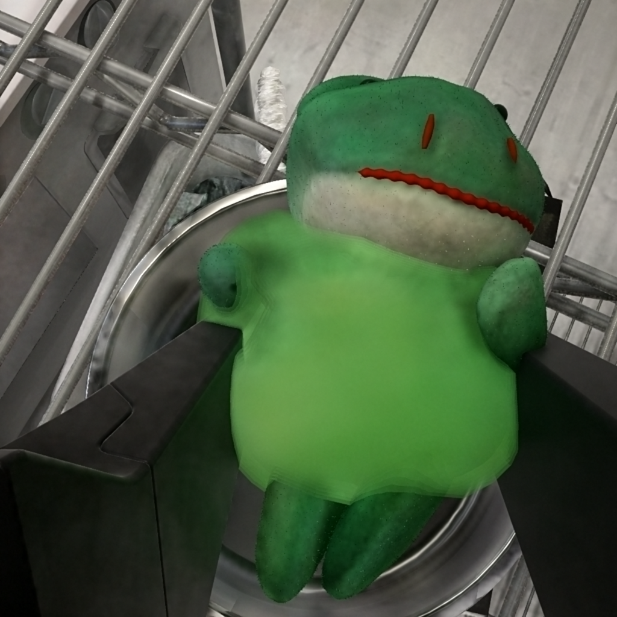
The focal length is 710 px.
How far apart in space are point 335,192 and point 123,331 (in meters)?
0.077

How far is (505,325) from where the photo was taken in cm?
8.8

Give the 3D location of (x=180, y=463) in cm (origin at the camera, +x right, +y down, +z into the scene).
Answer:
(-1.3, 1.5, 7.0)

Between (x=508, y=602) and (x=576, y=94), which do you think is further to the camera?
(x=576, y=94)

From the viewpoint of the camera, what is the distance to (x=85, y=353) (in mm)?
179

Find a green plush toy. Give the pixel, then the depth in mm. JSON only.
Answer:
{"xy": [432, 349], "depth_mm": 88}

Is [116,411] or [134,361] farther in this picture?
[134,361]

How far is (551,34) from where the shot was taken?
1038mm

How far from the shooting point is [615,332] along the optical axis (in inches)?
7.12

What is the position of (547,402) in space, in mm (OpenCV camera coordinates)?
(28, 11, 83)

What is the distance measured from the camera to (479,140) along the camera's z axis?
90 mm

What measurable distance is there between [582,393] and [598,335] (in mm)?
920

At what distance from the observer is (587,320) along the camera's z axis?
20.8 centimetres

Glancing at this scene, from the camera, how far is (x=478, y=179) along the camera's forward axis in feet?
0.287

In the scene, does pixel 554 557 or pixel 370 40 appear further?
pixel 370 40

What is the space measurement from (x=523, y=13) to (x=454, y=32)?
109 mm

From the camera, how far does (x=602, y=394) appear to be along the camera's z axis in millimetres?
76

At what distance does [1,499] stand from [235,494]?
0.136 metres
